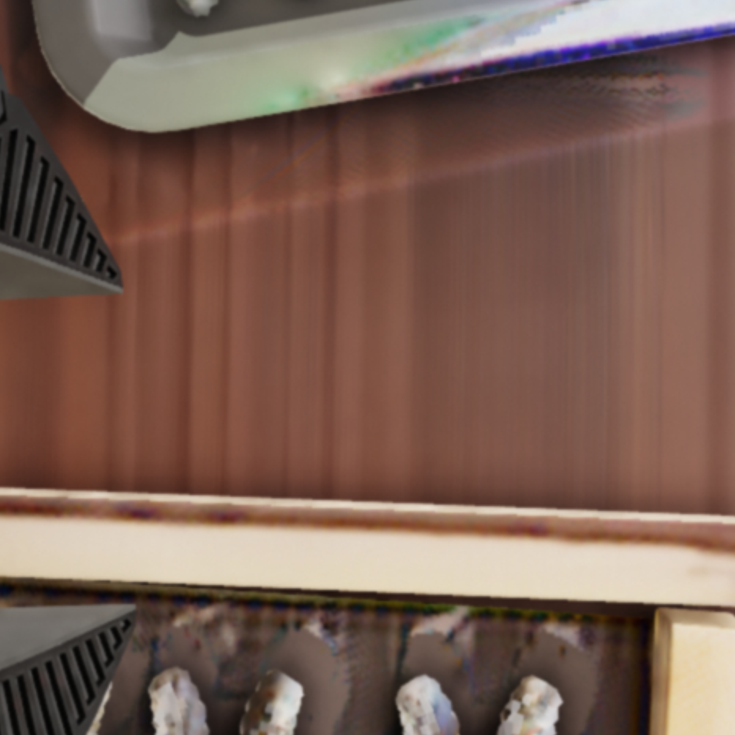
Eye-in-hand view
Does the spot at pixel (193, 551) appear on the left or right relative to the tool tip? Right
